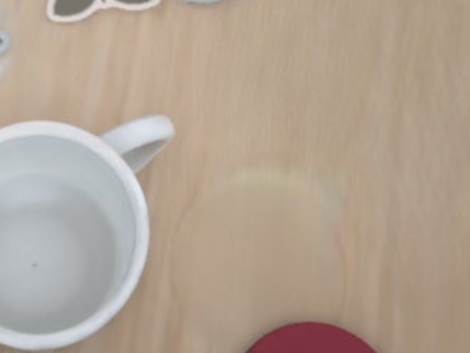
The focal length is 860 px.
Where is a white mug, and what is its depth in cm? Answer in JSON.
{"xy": [53, 210], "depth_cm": 45.2}
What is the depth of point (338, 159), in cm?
49.1
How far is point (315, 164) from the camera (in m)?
0.488
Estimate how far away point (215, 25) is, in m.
0.516
